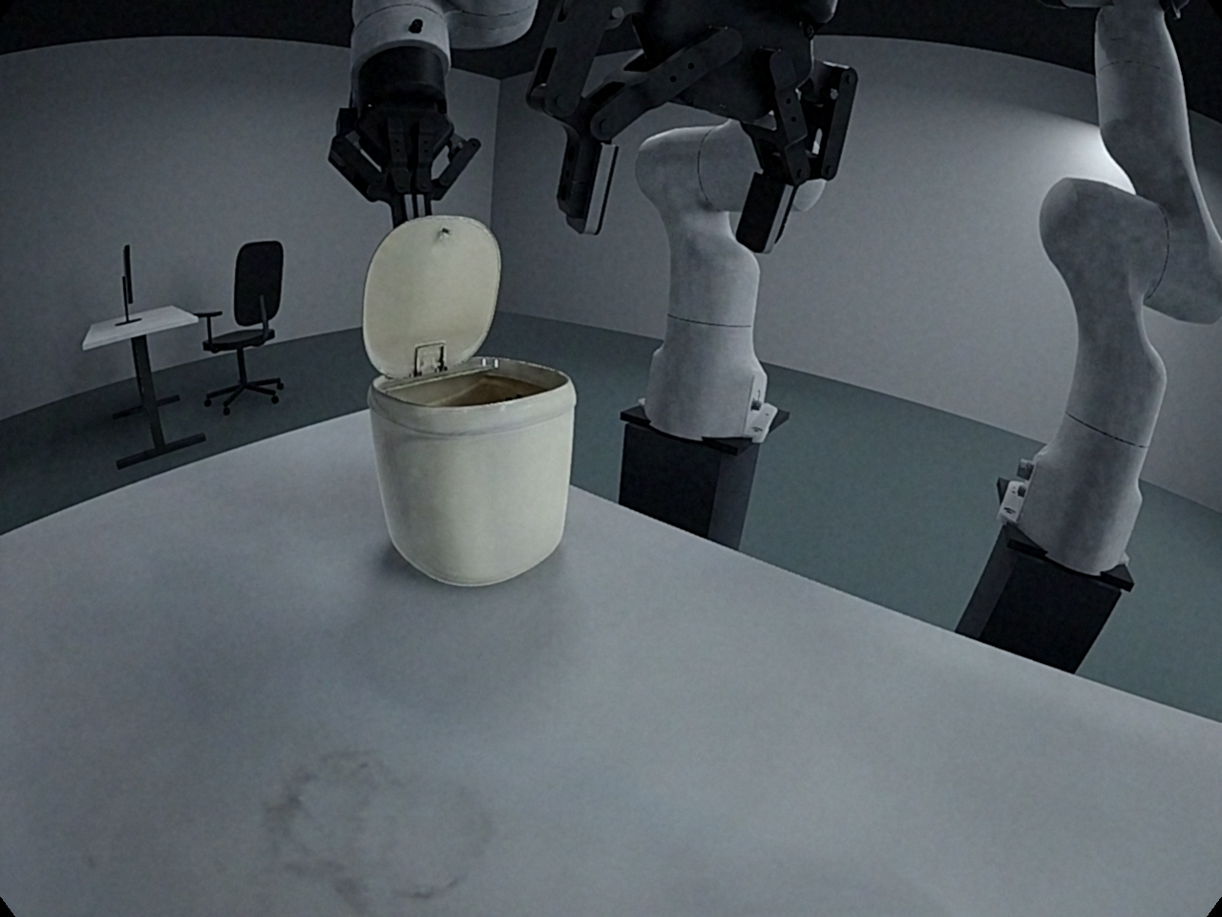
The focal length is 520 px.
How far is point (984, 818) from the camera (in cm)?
17.0
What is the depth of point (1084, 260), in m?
0.31
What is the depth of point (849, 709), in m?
0.25
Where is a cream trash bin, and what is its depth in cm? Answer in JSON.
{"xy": [478, 453], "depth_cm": 28.8}
